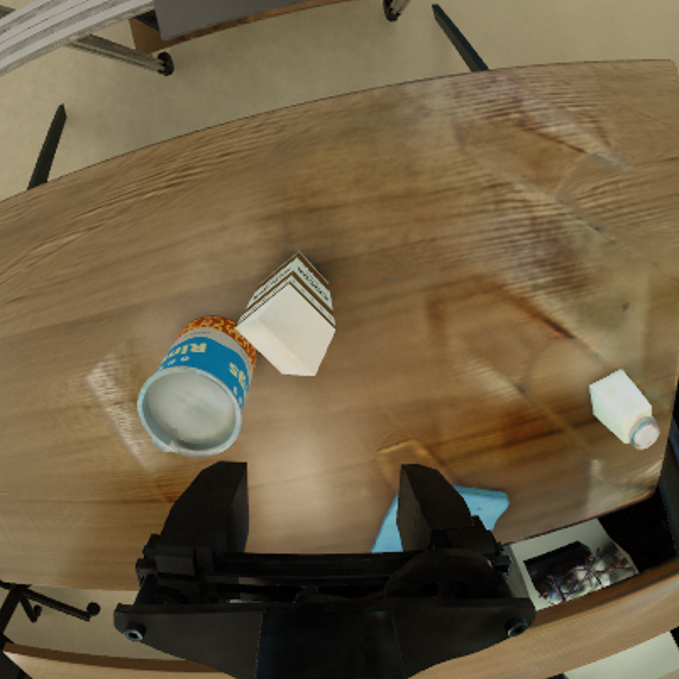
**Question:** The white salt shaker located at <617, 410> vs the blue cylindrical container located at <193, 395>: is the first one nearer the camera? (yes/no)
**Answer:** no

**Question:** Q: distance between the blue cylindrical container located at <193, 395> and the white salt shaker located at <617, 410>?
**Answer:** approx. 32.0 cm

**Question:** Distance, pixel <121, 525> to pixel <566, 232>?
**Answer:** approx. 48.8 cm

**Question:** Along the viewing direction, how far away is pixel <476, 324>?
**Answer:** approx. 35.7 cm

